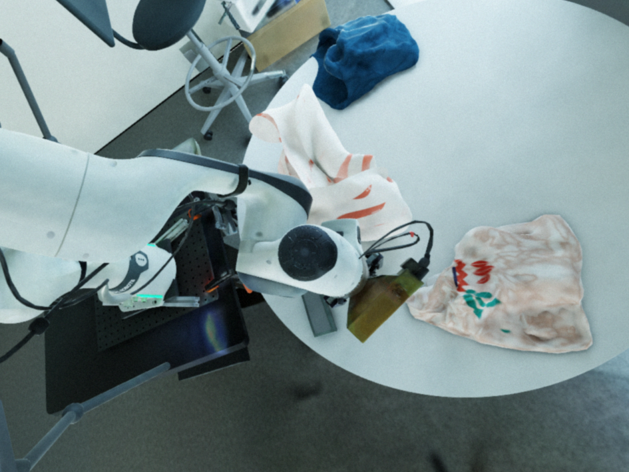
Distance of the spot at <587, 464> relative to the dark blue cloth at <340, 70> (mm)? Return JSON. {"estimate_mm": 1488}
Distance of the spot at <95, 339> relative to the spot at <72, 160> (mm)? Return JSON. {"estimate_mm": 892}
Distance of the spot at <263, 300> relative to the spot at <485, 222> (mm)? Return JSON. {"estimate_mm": 1046}
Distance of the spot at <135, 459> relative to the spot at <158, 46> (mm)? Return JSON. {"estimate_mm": 2144}
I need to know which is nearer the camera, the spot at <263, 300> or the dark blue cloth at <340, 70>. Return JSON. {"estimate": "dark blue cloth at <340, 70>"}
